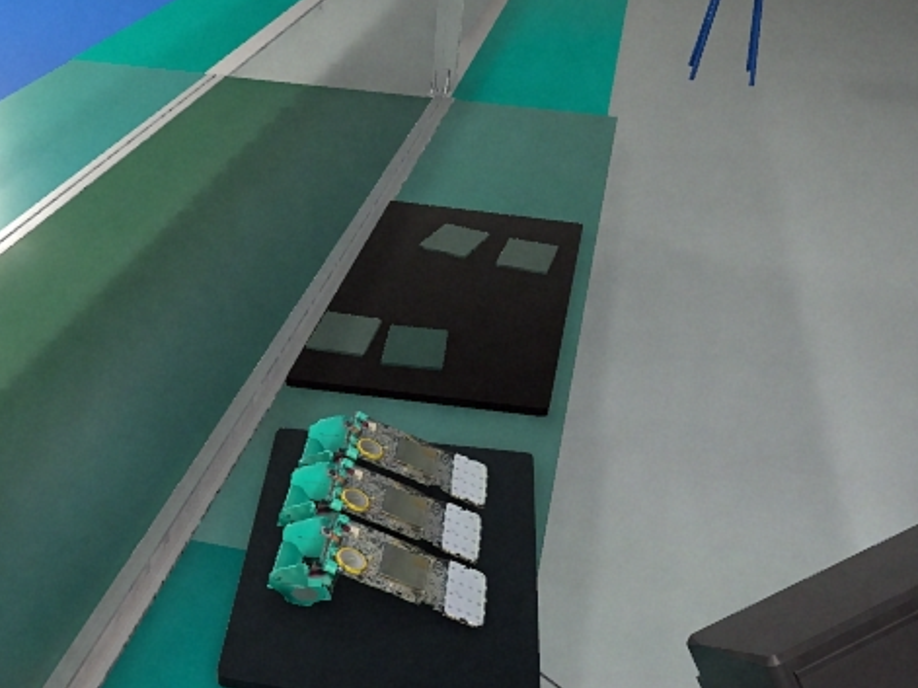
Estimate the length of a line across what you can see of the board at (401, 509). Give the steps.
Physical span ~ 17.4 cm
Edge pixels: (290, 488), (480, 524)
Span in pixels = sqrt((480 - 290)**2 + (524 - 488)**2) = 193 px
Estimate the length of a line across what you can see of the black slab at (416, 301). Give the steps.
Physical span ~ 28.3 cm
Edge pixels: (335, 292), (565, 320)
Span in pixels = sqrt((565 - 335)**2 + (320 - 292)**2) = 232 px
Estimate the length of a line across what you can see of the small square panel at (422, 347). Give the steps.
Physical span ~ 6.6 cm
Edge pixels: (386, 344), (444, 350)
Span in pixels = sqrt((444 - 386)**2 + (350 - 344)**2) = 58 px
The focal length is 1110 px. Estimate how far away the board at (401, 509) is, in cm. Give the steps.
Distance = focal length * physical span / span in pixels = 1110 * 17.4 / 193 = 100.1 cm
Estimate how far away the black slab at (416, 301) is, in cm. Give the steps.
Distance = focal length * physical span / span in pixels = 1110 * 28.3 / 232 = 135.4 cm
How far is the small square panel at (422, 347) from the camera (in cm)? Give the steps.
Distance = focal length * physical span / span in pixels = 1110 * 6.6 / 58 = 126.3 cm
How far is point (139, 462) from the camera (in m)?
1.082
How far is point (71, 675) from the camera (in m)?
0.839
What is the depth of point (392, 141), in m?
1.900
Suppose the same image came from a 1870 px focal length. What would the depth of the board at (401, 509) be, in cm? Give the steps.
Distance = focal length * physical span / span in pixels = 1870 * 17.4 / 193 = 168.6 cm
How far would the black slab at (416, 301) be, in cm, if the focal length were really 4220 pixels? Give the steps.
Distance = focal length * physical span / span in pixels = 4220 * 28.3 / 232 = 514.8 cm
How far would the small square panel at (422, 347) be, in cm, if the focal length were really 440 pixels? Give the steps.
Distance = focal length * physical span / span in pixels = 440 * 6.6 / 58 = 50.1 cm
